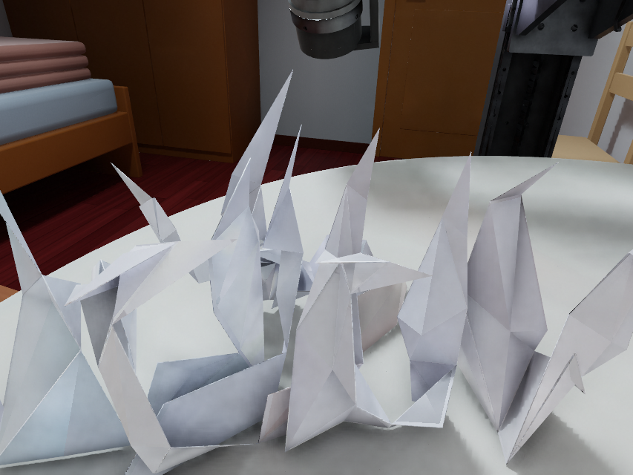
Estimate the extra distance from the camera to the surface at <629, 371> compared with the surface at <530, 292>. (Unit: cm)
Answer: 3.2 cm.
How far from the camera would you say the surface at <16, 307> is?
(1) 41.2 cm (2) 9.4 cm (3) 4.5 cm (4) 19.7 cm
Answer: 4
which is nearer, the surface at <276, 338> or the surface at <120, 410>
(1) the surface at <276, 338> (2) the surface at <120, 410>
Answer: 2
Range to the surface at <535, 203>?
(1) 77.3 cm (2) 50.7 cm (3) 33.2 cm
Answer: 3
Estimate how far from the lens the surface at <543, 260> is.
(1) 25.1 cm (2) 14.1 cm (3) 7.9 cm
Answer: 1
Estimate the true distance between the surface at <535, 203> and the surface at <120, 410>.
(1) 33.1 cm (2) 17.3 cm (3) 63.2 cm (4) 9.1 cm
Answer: 1
